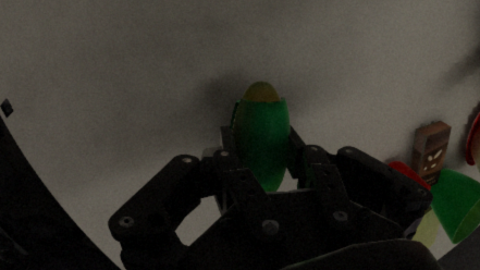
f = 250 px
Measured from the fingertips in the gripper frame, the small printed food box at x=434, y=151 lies 21 centimetres right, 3 centimetres down and 1 centimetre forward.
